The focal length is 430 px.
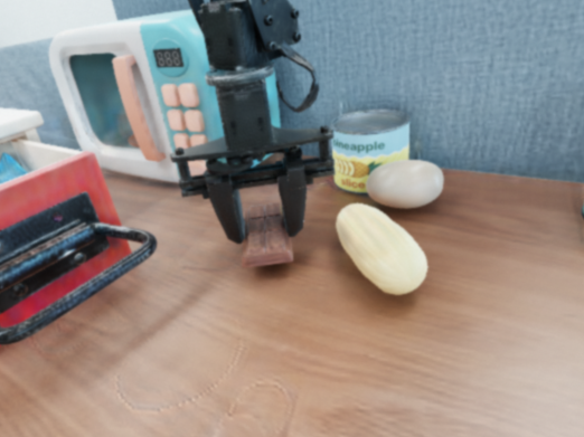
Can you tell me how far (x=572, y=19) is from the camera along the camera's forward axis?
1.014ft

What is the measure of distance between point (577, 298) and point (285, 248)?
159 mm

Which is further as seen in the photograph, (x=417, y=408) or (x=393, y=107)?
(x=393, y=107)

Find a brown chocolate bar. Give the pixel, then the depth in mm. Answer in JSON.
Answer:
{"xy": [273, 244], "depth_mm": 270}

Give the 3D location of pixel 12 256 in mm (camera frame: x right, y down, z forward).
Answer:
(-160, 22, 235)

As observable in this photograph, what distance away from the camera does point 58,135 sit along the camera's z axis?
1.782 feet

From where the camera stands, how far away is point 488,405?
18.1 centimetres

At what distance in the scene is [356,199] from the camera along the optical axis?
1.186ft

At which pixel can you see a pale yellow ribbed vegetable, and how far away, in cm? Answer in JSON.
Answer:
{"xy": [384, 258], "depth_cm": 23.1}

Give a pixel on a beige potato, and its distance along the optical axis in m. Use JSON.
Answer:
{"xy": [424, 182], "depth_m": 0.316}

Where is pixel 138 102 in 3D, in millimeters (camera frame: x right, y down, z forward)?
(-139, -105, 385)

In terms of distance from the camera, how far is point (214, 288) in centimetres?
27.2

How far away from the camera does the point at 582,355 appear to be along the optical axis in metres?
0.20

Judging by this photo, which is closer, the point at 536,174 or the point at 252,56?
the point at 252,56

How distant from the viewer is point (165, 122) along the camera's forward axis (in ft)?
1.30

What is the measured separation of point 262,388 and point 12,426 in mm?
120

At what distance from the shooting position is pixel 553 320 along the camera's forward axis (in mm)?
221

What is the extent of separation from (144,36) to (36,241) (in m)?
0.20

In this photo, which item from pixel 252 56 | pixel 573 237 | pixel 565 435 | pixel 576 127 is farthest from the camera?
pixel 576 127

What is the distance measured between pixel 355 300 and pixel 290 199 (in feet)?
0.24
